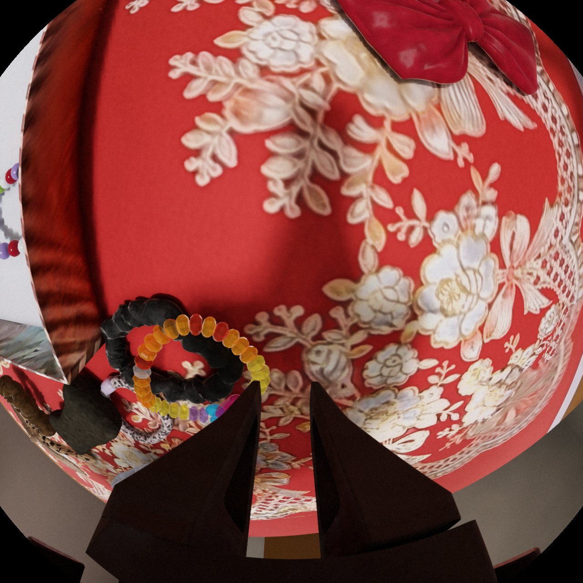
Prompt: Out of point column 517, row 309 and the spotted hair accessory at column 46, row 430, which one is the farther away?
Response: the spotted hair accessory at column 46, row 430

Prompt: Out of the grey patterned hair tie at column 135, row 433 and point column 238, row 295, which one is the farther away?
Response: the grey patterned hair tie at column 135, row 433

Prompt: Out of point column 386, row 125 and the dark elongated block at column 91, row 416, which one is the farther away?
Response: the dark elongated block at column 91, row 416

